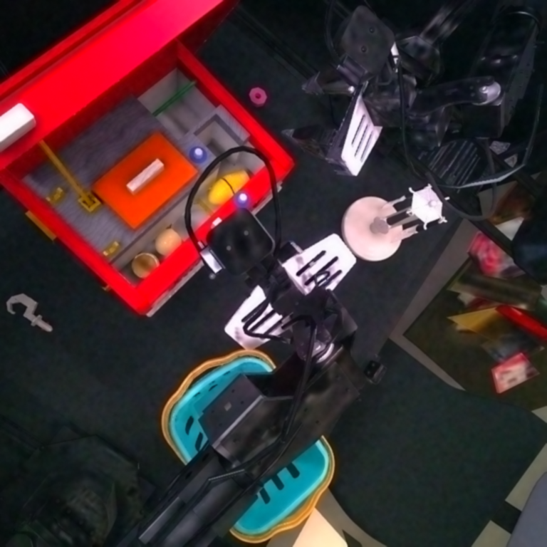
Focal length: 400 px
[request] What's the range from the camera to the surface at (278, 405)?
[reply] 0.270 meters.
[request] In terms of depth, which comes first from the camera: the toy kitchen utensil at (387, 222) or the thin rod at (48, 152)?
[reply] The thin rod.
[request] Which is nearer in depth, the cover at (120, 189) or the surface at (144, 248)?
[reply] The cover at (120, 189).
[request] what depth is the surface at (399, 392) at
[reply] 1.033 meters.
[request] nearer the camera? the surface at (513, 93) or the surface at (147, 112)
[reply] The surface at (513, 93).
